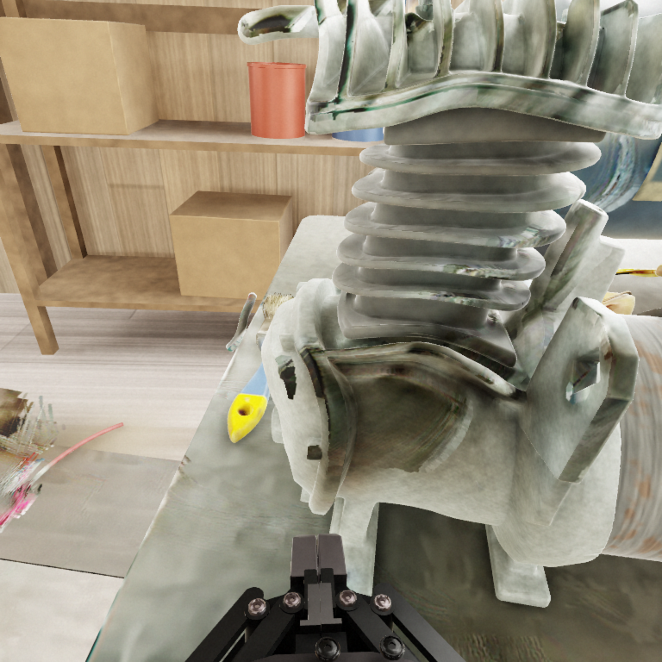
Operator: Looking down the gripper's axis, how far ahead of the tips is the compressor motor seen at <520, 383>?
Robot: ~0.035 m
Operator: Check whether the end effector's approach axis comes within 0.05 m of the compressor motor seen at <520, 383>.
Robot: no
Operator: To aim at pixel <652, 339>, where should the TCP go, across and up or down?
Robot: right: 0.153 m / up: 0.056 m
Operator: Gripper-to-pixel <537, 226> alignment offset, please.
Robot: right: 0.085 m / up: 0.108 m
Operator: From the fingertips, how far forward (along the gripper axis) is pixel <236, 471>?
Robot: ~0.125 m
Operator: Depth to pixel <537, 226>, please.
Robot: ~0.175 m
Operator: How far forward is pixel <652, 339>, measured from the fingertips along where the gripper points?
Robot: ~0.052 m
